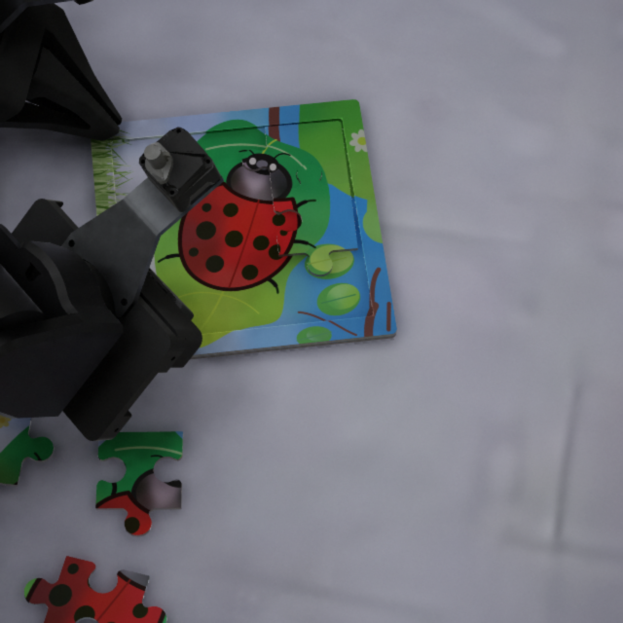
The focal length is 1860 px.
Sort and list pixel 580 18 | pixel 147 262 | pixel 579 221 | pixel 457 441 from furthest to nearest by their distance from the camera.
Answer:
pixel 580 18 > pixel 579 221 > pixel 457 441 > pixel 147 262

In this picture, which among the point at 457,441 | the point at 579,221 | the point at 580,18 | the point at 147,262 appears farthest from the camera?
the point at 580,18

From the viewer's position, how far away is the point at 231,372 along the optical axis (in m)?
0.941

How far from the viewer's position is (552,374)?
94.2 centimetres

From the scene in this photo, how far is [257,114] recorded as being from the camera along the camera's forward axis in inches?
39.87

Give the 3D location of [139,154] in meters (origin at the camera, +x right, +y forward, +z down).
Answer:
(-0.093, 1.002, -0.085)

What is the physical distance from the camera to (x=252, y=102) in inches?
40.27

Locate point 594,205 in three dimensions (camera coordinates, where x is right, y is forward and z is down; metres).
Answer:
(0.151, 0.991, -0.056)

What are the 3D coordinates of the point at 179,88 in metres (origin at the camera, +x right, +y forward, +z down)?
(-0.073, 1.027, -0.124)

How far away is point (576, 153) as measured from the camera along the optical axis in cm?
100.7

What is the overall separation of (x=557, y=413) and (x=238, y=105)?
9.79 inches

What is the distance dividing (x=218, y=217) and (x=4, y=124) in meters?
0.123

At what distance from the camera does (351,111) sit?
101.4 centimetres

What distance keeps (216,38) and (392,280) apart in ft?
0.604

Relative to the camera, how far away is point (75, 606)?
34.51 inches

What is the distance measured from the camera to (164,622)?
2.864 ft

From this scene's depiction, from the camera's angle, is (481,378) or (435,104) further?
(435,104)

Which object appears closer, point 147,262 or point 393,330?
point 147,262

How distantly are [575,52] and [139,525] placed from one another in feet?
1.210

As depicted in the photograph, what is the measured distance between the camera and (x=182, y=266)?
3.177 feet

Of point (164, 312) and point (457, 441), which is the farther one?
point (457, 441)

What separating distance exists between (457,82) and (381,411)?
20.8 cm

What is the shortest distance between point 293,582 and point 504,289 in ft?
0.640
